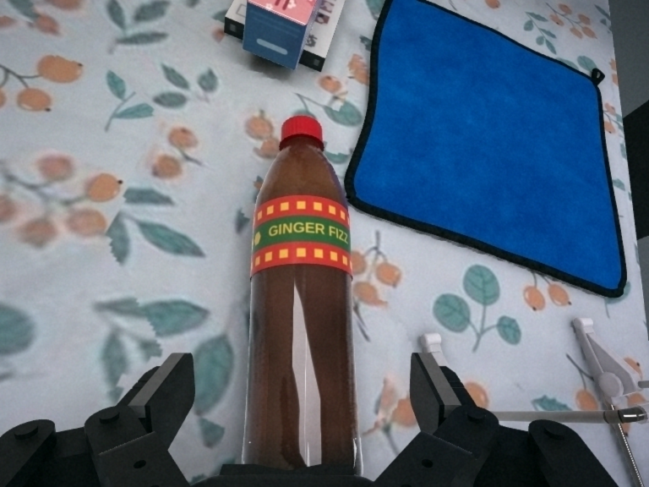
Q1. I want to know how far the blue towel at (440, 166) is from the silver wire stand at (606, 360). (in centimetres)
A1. 20.5 cm or so.

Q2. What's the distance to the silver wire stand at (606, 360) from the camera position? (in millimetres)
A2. 307 mm or so.

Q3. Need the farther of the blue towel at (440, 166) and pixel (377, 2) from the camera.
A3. Looks like pixel (377, 2).

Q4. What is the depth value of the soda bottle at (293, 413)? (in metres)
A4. Its depth is about 0.188 m.

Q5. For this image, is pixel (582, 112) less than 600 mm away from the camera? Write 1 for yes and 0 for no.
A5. 1

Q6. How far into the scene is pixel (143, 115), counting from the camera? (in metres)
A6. Around 0.299 m.

